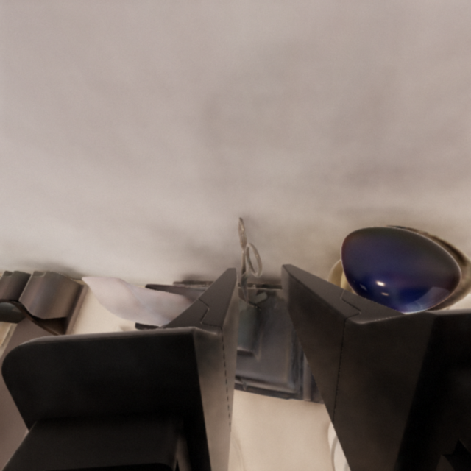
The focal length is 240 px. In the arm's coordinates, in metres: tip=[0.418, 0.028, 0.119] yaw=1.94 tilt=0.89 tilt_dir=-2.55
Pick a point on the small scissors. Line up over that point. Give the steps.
Small scissors: pixel (243, 231)
Spot straight below the gripper: (286, 321)
Offset right in the picture ≈ -0.008 m
Offset up in the picture ≈ 0.032 m
Picture right, in the arm's axes = (cos(yaw), sin(yaw)) = (cos(1.94), sin(1.94)) = (-0.361, 0.933)
Picture up, in the arm's axes = (-sin(yaw), cos(yaw)) = (-0.933, -0.361)
Move = offset right * picture right + offset up * picture up = -0.008 * (-0.361, 0.933) + 0.032 * (-0.933, -0.361) = (-0.027, -0.019) m
Target = tip + move = (0.418, 0.028) + (-0.027, -0.019) = (0.391, 0.009) m
Distance to move = sqrt((-0.027)^2 + (-0.019)^2) = 0.033 m
Already lined up (within 0.02 m)? 0.033 >= 0.02, so no
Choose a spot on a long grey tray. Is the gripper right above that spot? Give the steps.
Long grey tray: pixel (68, 299)
Spot straight below the gripper: (286, 321)
Offset right in the picture ≈ -0.293 m
Offset up in the picture ≈ 0.067 m
Picture right, in the arm's axes = (cos(yaw), sin(yaw)) = (cos(1.94), sin(1.94)) = (-0.361, 0.933)
Picture up, in the arm's axes = (-sin(yaw), cos(yaw)) = (-0.933, -0.361)
Move = offset right * picture right + offset up * picture up = -0.293 * (-0.361, 0.933) + 0.067 * (-0.933, -0.361) = (0.043, -0.298) m
Target = tip + move = (0.418, 0.028) + (0.043, -0.298) = (0.461, -0.270) m
Distance to move = sqrt(0.043^2 + (-0.298)^2) = 0.301 m
Lined up (within 0.02 m)? 0.301 >= 0.02, so no
